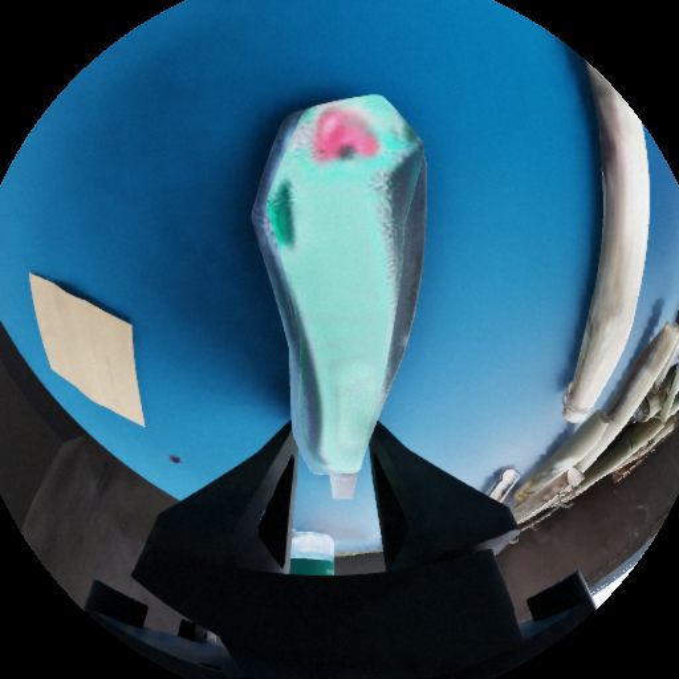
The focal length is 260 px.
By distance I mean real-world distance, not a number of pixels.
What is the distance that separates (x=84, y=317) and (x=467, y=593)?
0.549 feet

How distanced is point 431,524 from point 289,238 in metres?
0.068

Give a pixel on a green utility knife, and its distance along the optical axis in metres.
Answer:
[329, 223], 0.053 metres

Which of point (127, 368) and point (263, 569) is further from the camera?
point (127, 368)

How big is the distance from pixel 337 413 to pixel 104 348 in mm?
123

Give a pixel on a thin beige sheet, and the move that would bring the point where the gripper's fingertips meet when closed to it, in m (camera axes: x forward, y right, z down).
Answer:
(85,329), offset (-0.026, -0.128, -0.046)

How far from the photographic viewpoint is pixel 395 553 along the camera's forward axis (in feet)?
0.226

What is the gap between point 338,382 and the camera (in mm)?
77

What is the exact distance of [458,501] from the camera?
0.045 meters

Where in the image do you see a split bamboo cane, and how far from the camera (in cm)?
(508,474), 16.9 cm

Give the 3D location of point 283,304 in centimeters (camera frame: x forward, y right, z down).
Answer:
(6.7, -1.5, -0.9)

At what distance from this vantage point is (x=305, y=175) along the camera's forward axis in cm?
4.7

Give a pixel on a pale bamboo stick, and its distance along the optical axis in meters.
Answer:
(610,322), 0.068 meters

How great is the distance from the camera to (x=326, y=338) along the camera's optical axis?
0.226 feet

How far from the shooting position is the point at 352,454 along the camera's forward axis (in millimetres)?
97

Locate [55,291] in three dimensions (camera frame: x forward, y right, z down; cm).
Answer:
(7.4, -15.1, -2.6)

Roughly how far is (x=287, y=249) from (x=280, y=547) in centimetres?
9.8

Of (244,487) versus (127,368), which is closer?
(244,487)

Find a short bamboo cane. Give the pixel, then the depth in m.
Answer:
(561, 459), 0.143 m

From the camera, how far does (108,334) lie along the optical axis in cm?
8.9

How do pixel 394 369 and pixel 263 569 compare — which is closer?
pixel 263 569

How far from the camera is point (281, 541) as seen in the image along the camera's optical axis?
0.073 m
